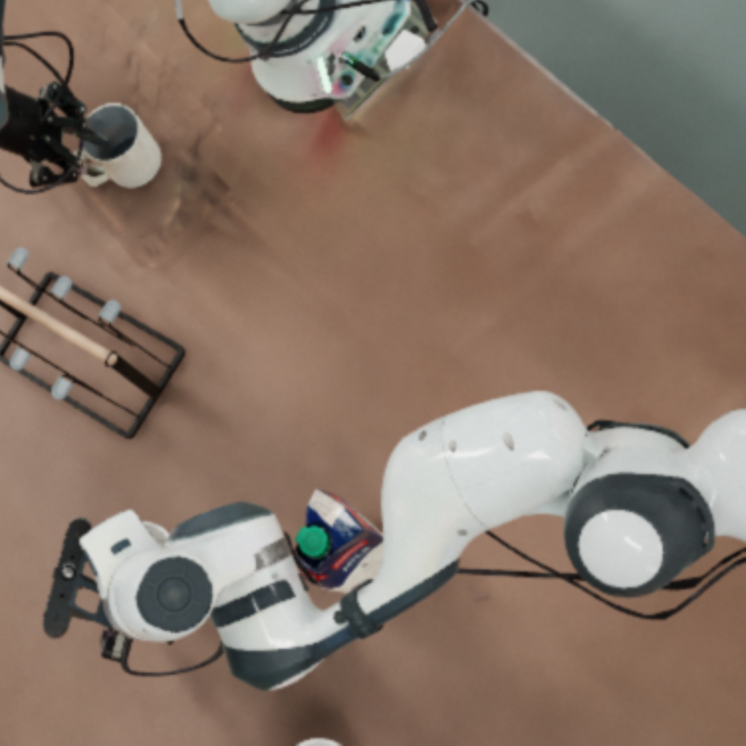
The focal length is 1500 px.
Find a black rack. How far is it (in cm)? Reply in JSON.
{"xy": [64, 385], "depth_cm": 176.7}
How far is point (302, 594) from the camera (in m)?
1.457
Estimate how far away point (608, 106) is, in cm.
264.9
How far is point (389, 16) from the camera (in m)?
1.949
